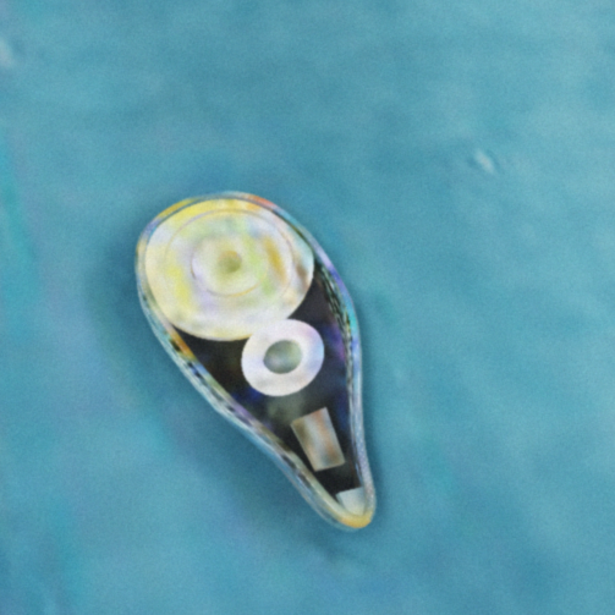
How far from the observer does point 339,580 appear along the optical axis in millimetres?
129

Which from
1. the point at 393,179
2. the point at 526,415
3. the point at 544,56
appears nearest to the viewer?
the point at 526,415

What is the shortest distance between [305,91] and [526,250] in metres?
0.079

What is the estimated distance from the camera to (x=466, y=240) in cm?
16.7

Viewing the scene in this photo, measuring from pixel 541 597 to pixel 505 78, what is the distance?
0.150 m

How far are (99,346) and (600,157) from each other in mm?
155

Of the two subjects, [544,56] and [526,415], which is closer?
[526,415]

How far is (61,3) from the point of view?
7.11 inches

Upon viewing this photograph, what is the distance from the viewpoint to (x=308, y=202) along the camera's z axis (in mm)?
165

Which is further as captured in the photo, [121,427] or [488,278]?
[488,278]

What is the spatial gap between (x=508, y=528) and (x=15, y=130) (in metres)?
0.156

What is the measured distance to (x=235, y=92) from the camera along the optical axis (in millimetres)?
176

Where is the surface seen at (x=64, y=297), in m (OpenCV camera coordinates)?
(-0.056, -0.002, 0.146)

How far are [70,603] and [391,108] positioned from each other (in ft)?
0.488

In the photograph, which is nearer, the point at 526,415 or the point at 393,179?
the point at 526,415

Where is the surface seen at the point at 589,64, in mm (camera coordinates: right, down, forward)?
(96, -83, 201)

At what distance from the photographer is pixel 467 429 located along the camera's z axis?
5.73 inches

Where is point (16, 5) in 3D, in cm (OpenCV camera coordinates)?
(-8.4, -8.7, 17.8)

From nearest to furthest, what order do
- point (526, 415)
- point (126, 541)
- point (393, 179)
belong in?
point (126, 541) → point (526, 415) → point (393, 179)

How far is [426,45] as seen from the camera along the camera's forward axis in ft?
0.637

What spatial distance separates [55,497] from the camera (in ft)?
0.423

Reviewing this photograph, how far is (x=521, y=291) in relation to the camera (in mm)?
162

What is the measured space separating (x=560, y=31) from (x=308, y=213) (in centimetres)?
12.0
